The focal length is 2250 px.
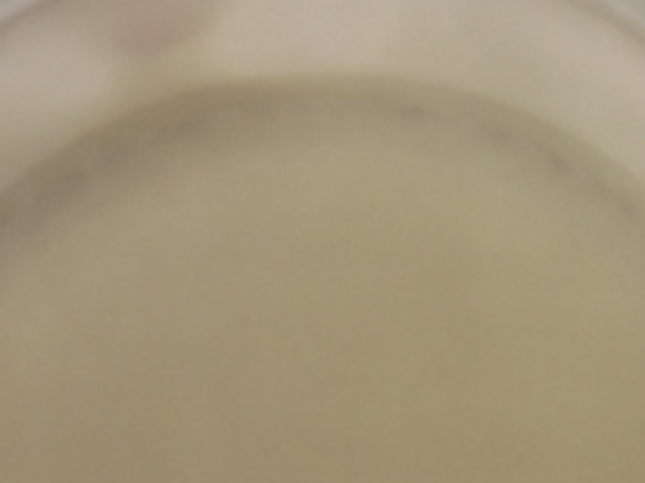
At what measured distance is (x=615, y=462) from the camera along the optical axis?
0.455 ft

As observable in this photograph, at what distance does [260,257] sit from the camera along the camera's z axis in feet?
0.469

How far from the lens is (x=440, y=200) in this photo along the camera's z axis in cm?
14.3

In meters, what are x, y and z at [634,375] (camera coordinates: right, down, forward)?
(0.019, 0.008, 0.140)

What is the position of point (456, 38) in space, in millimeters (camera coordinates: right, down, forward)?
(8, -12, 135)

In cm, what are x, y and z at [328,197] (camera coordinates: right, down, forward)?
(0.0, -0.3, 14.4)

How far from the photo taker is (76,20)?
0.128 m

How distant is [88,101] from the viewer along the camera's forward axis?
13.8 cm

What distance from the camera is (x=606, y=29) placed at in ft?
0.409

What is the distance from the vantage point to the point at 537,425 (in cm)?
14.0

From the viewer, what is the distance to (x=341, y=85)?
0.471 ft

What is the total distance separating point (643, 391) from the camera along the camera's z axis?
0.140 metres
